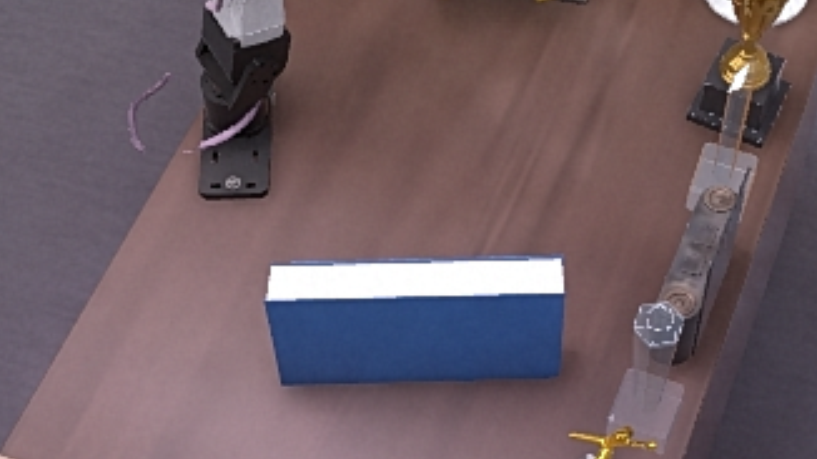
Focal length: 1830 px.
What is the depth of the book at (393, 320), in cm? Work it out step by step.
Real span ≈ 26.6 cm
Edge pixels: (268, 324), (563, 316)
Span in the image = √((563 - 268)² + (324 - 316)²) = 295 px
Depth = focal length × real span / span in the image = 1830 × 26.6 / 295 = 165.0 cm
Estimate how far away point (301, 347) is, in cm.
169.2
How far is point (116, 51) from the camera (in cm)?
271.5
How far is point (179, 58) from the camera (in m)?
2.717
